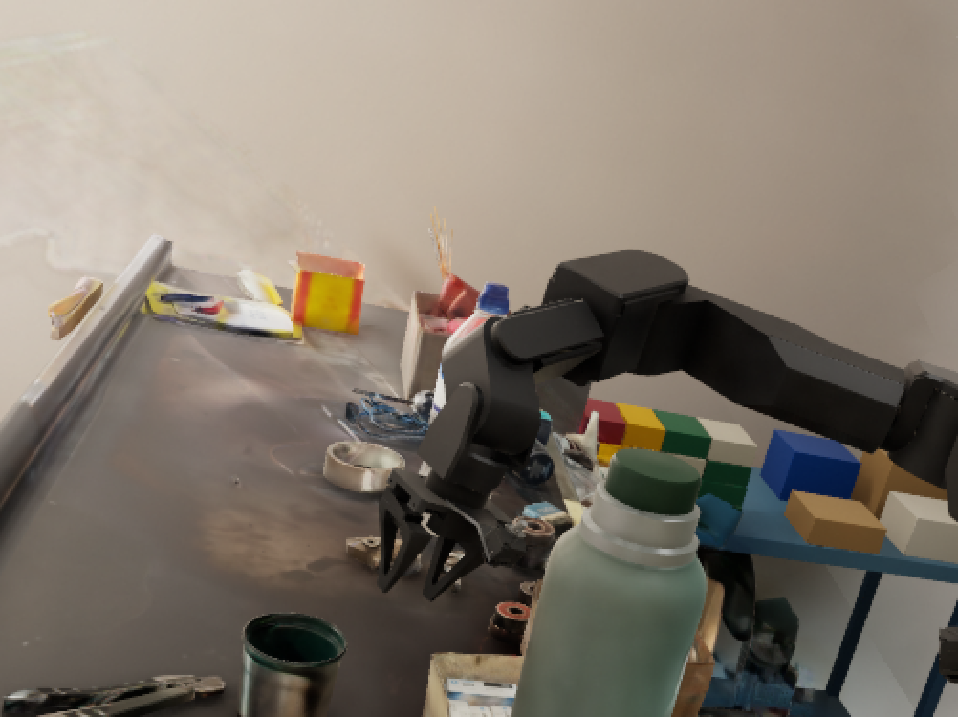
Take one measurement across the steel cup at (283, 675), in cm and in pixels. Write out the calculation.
Actual span ≈ 6.8 cm
Edge pixels: (241, 672), (336, 680)
Apparent span = sqrt((336 - 241)^2 + (680 - 672)^2) = 95 px
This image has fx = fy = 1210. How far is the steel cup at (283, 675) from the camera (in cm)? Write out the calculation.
Depth = focal length * actual span / apparent span = 1210 * 6.8 / 95 = 86.6 cm
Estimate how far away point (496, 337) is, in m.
1.04
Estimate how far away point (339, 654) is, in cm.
89.3
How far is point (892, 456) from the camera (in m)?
1.29
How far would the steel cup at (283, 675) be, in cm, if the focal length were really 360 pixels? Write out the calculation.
Depth = focal length * actual span / apparent span = 360 * 6.8 / 95 = 25.8 cm
